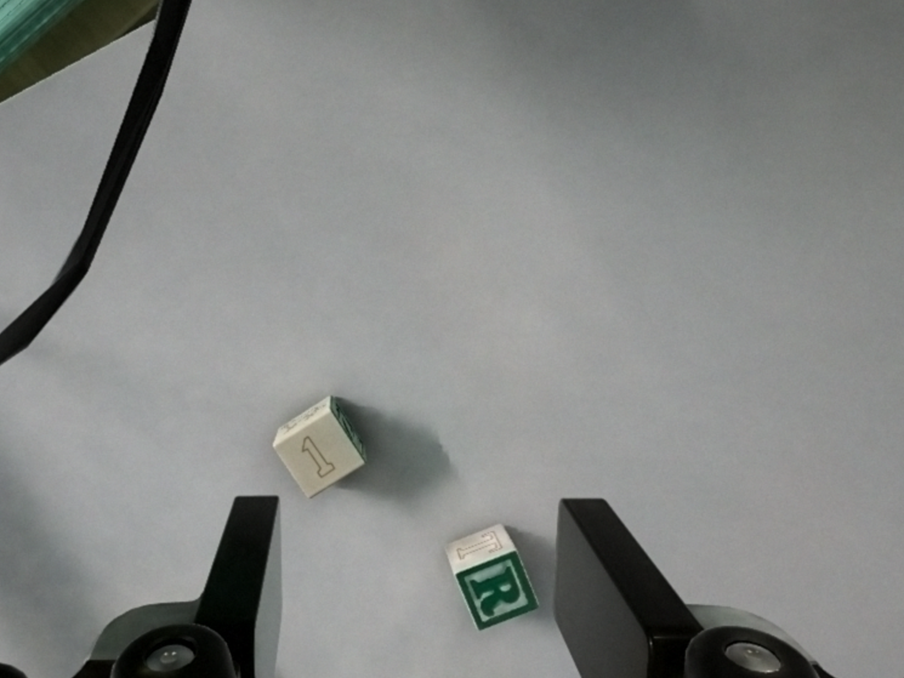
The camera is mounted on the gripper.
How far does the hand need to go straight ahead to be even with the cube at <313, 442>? 19.3 centimeters.
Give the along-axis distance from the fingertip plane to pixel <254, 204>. 23.2 centimeters.
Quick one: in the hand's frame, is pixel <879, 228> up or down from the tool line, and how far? Up 3.6 centimeters.
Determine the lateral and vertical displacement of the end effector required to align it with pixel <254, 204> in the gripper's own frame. Left 5.4 centimeters, up 4.7 centimeters.
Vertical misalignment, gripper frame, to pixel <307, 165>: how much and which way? Up 6.5 centimeters.
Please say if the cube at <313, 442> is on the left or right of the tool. Left.
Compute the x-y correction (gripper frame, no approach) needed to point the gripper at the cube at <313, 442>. Left 2.6 centimeters, down 5.3 centimeters.
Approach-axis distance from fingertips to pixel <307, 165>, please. 23.4 centimeters.
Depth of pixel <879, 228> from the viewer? 34.5 centimeters.
